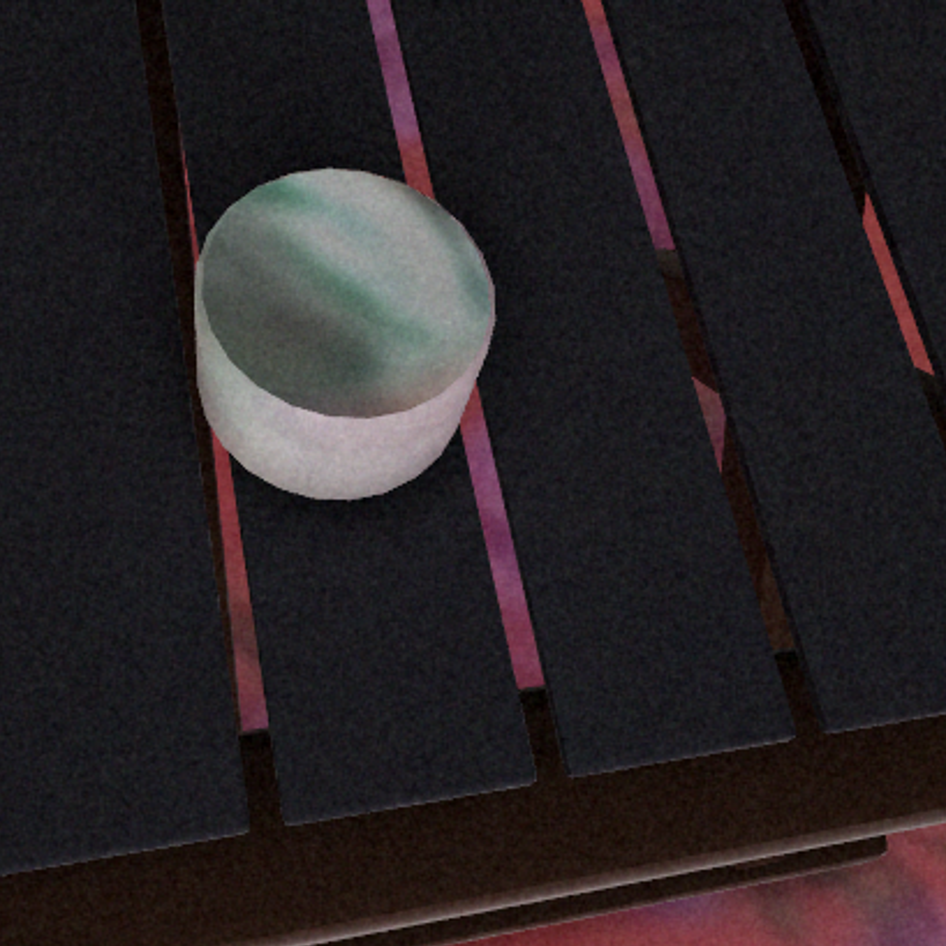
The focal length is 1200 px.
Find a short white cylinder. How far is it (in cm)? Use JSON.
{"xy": [308, 304], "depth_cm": 15.9}
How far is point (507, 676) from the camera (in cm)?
17.3
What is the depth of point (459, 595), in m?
0.176
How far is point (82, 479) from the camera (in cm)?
17.3
